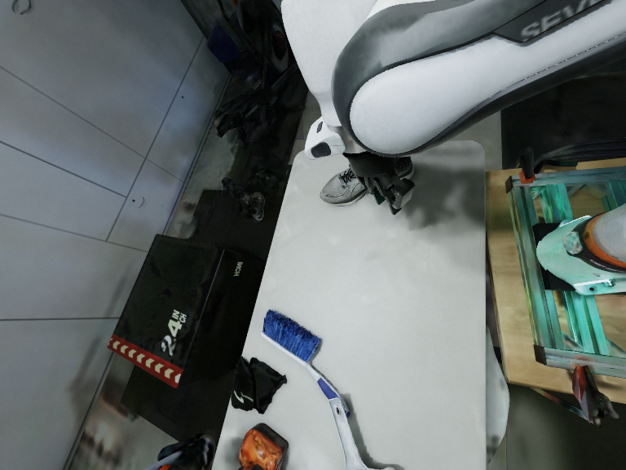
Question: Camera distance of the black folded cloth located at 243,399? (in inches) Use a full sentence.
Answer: From the viewpoint of this photo, the black folded cloth located at 243,399 is 23.3 inches away.

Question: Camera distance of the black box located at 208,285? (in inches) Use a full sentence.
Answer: From the viewpoint of this photo, the black box located at 208,285 is 48.9 inches away.

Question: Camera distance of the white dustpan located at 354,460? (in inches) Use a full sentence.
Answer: From the viewpoint of this photo, the white dustpan located at 354,460 is 18.1 inches away.

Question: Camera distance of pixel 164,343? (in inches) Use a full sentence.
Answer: From the viewpoint of this photo, pixel 164,343 is 48.0 inches away.

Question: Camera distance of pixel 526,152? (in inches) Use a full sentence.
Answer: From the viewpoint of this photo, pixel 526,152 is 25.1 inches away.

